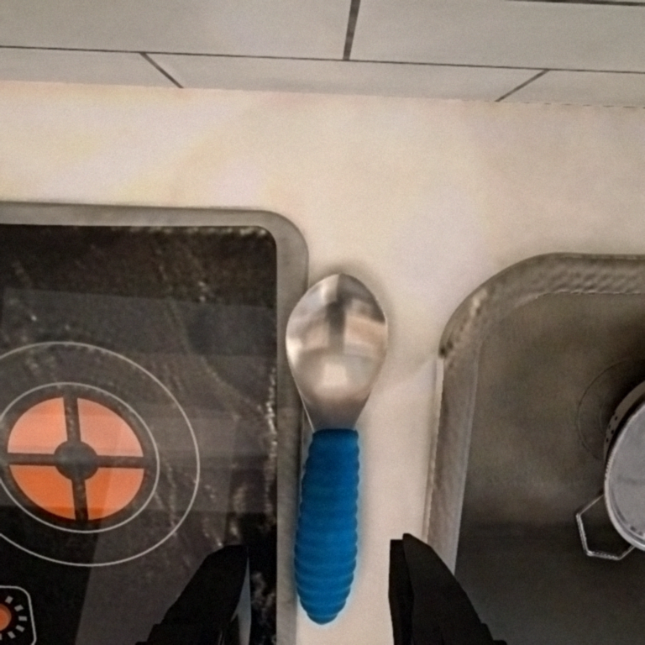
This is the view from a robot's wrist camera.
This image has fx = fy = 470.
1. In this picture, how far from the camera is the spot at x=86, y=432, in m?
0.17 m.
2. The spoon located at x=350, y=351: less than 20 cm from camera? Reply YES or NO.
YES.
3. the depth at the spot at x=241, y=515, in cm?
18 cm.
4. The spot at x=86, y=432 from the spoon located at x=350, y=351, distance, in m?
0.10 m.
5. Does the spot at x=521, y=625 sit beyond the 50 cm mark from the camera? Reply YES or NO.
NO.
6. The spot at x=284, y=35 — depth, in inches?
4 in.
